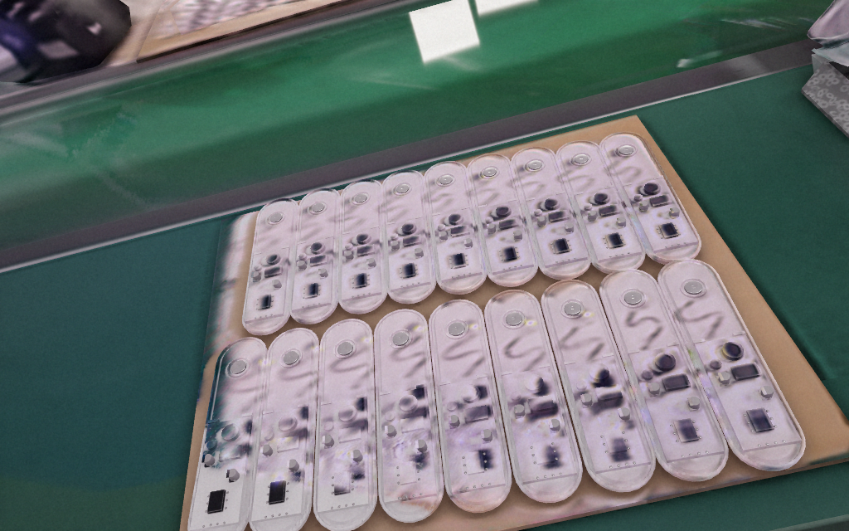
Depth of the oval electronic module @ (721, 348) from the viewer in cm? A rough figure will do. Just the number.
37

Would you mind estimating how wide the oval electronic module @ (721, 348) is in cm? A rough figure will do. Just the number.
4

